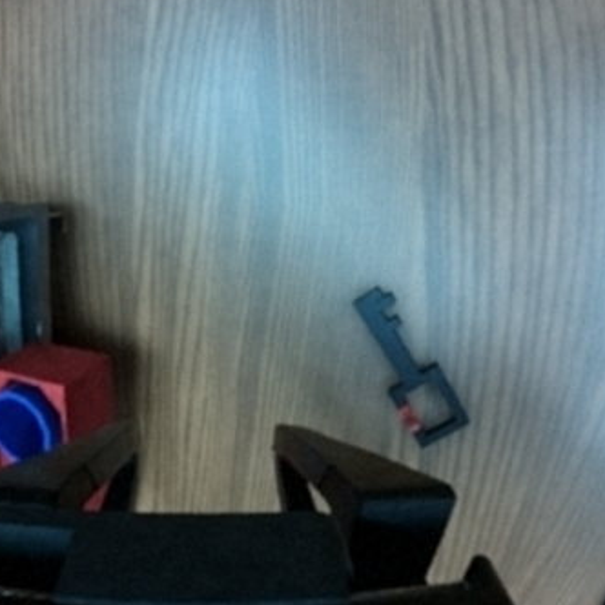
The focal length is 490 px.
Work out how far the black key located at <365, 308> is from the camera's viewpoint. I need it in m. 0.258
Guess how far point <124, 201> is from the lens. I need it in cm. 27.9
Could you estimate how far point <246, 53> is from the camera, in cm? 24.7
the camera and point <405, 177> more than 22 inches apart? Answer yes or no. no
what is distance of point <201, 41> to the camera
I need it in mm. 249
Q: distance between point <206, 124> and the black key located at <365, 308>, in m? 0.133
